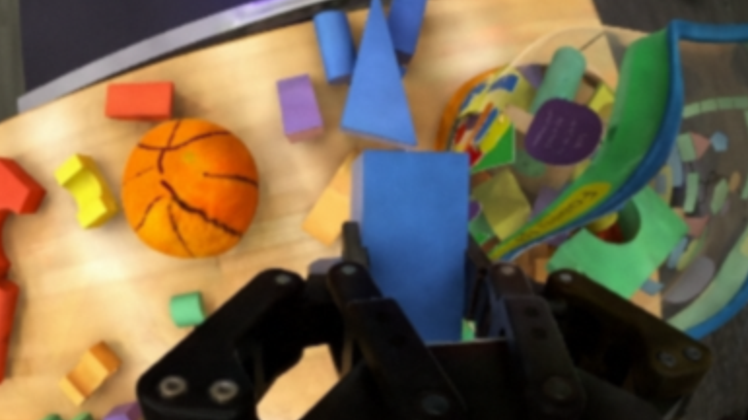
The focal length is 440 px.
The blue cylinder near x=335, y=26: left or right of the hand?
left
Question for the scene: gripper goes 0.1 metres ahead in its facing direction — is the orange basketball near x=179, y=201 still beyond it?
yes
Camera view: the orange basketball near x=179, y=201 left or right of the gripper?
left
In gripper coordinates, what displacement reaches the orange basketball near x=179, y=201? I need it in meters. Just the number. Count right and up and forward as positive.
[-0.153, -0.049, 0.182]
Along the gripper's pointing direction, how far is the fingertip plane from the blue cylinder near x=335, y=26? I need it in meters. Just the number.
0.313
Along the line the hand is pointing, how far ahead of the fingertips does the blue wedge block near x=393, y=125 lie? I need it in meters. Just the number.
0.239
